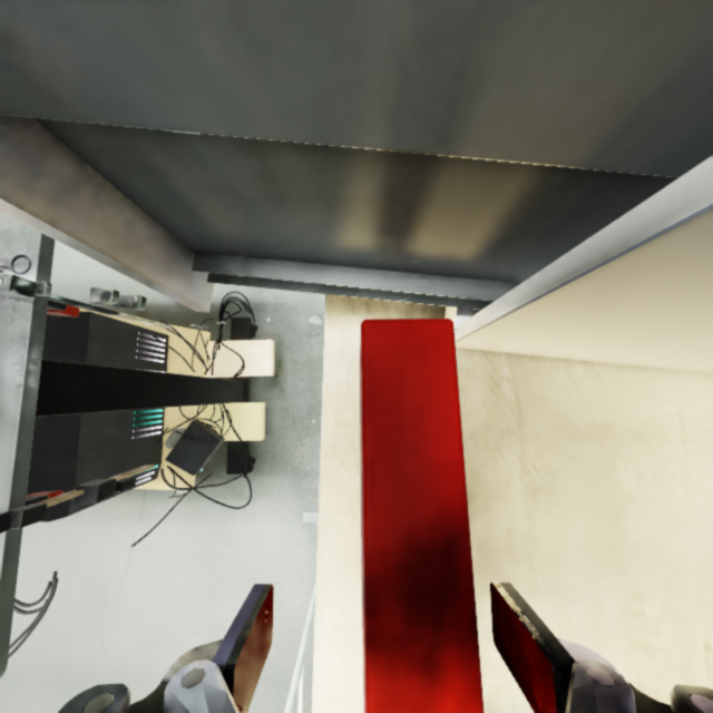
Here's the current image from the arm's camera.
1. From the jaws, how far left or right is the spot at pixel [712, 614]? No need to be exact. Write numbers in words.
right by fourteen inches
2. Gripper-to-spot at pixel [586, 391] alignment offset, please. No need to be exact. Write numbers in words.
right by nine inches, up by three inches
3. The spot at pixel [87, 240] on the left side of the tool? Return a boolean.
true
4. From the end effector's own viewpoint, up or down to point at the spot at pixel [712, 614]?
down
